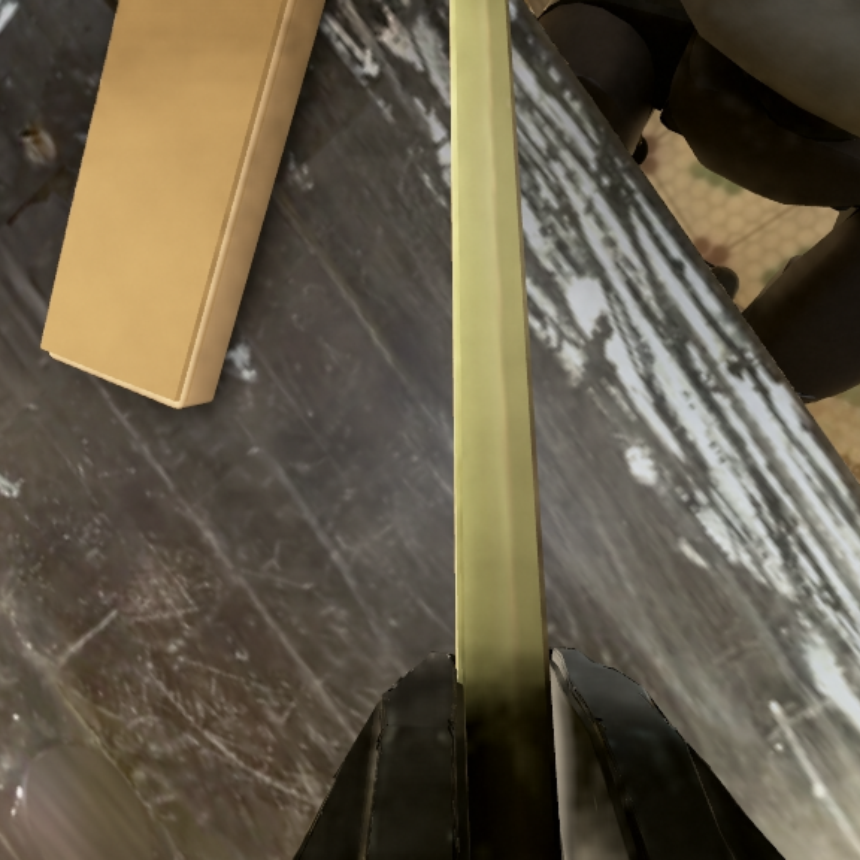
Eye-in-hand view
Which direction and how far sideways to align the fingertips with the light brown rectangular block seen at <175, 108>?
I'd say 0.10 m left.
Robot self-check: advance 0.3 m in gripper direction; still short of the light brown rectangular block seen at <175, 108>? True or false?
False.
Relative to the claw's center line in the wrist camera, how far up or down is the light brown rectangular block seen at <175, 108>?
Move 0.10 m up.
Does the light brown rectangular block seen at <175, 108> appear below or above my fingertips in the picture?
The light brown rectangular block seen at <175, 108> appears above the fingertips in the picture.
